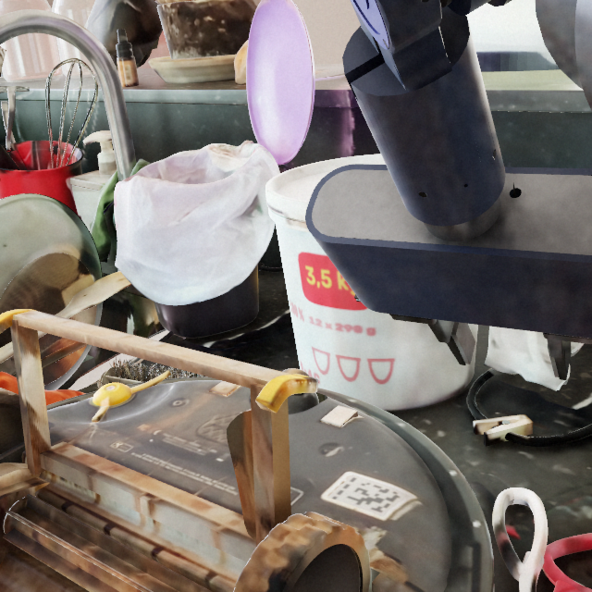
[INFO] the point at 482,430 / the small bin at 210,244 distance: 29.8 cm.
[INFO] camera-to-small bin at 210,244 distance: 68.7 cm.
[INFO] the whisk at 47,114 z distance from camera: 105.5 cm.
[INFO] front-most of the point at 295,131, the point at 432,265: The point at 432,265.
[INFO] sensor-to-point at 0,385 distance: 60.3 cm.
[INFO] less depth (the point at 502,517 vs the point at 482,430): The point at 502,517.
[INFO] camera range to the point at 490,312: 38.3 cm.
